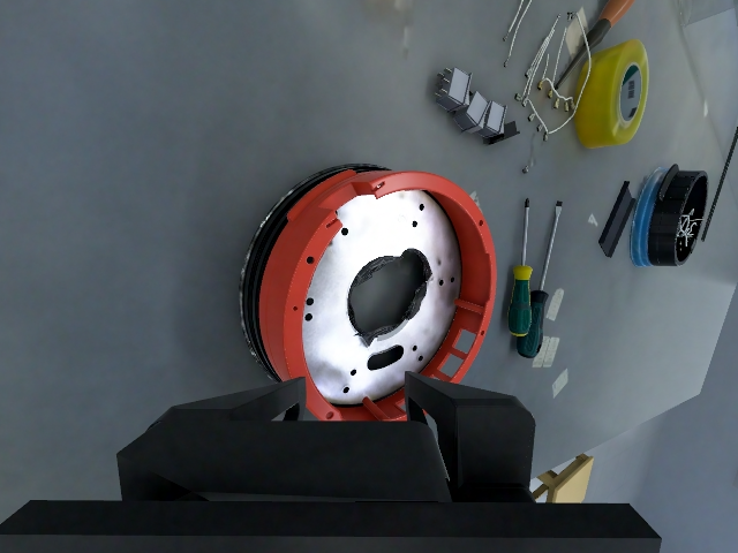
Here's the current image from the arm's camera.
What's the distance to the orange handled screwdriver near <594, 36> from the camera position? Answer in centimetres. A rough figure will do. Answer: Around 41 cm.
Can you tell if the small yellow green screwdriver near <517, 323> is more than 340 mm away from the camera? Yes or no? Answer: Yes.
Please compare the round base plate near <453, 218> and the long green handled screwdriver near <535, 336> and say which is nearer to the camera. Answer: The round base plate.
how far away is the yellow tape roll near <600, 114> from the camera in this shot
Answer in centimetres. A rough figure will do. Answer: Around 42 cm.
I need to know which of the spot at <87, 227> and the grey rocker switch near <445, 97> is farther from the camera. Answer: The grey rocker switch near <445, 97>.
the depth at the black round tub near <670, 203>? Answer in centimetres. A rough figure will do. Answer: Around 62 cm.
